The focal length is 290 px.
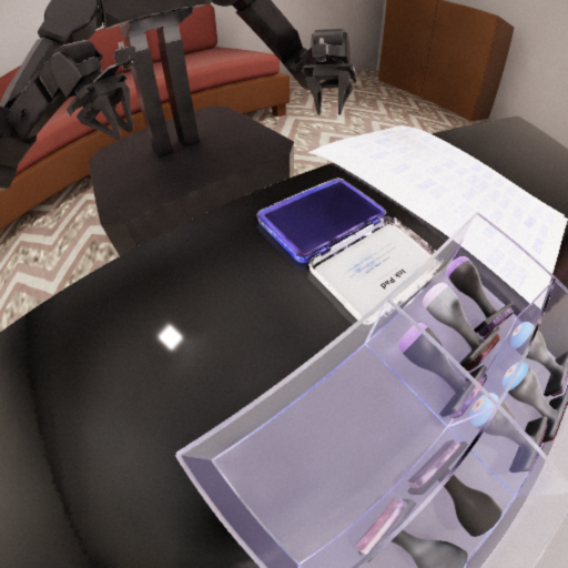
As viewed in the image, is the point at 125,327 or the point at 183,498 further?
the point at 125,327

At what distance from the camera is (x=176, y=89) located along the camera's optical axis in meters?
0.667

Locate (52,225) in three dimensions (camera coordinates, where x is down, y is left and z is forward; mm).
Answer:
(-265, 1051, 1008)

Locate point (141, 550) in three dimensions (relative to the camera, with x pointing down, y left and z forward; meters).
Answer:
(0.152, 0.081, 0.100)

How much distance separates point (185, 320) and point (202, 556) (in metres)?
0.153

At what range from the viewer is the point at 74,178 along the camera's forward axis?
1.041 m

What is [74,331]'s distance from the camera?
0.185 metres

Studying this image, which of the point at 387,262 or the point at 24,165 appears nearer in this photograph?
the point at 387,262

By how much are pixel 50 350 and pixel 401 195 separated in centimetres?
35.0

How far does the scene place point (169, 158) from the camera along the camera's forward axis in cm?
78.9

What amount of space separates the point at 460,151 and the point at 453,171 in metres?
0.085

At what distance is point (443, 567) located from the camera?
76mm

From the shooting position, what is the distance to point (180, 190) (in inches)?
26.71

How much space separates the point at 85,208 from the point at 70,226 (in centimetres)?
12.1

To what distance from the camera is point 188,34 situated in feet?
4.329

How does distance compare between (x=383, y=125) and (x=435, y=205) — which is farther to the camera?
(x=383, y=125)

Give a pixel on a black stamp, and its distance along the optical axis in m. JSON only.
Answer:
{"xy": [482, 507], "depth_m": 0.093}

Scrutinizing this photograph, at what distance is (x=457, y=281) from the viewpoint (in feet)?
0.620
